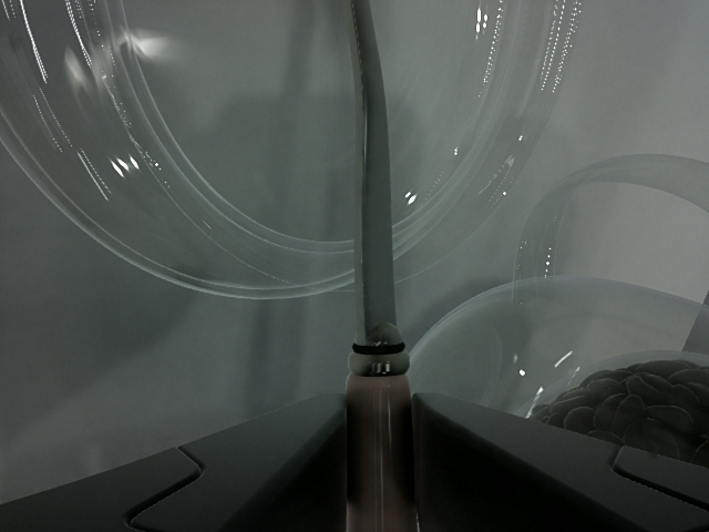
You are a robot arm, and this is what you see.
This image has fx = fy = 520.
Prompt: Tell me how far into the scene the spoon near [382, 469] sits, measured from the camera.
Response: roughly 6.7 cm

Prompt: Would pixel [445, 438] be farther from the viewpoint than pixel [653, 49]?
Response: no

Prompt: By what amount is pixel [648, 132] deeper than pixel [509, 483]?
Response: roughly 14.0 cm

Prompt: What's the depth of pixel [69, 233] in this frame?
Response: roughly 7.0 cm

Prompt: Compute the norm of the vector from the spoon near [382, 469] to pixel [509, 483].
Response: roughly 3.2 cm

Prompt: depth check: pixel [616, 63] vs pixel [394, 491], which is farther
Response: pixel [616, 63]

